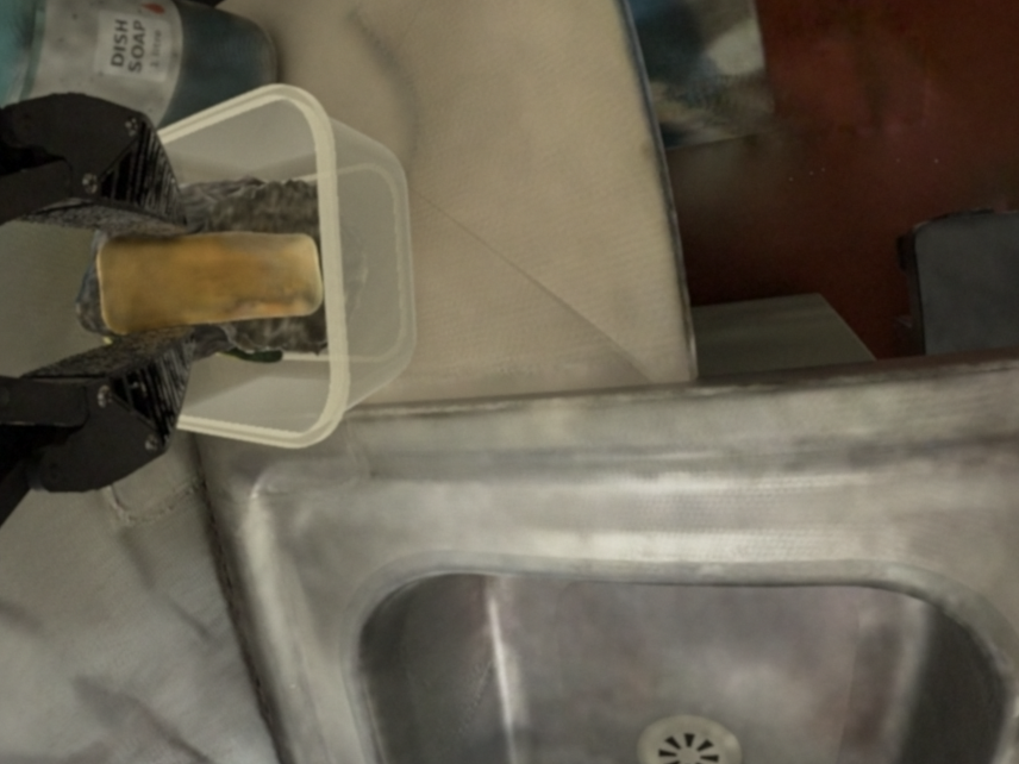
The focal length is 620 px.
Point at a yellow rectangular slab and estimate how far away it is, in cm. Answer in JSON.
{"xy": [142, 277], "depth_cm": 17.2}
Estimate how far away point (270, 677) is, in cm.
35.6
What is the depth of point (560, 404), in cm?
22.4
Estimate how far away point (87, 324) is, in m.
0.237
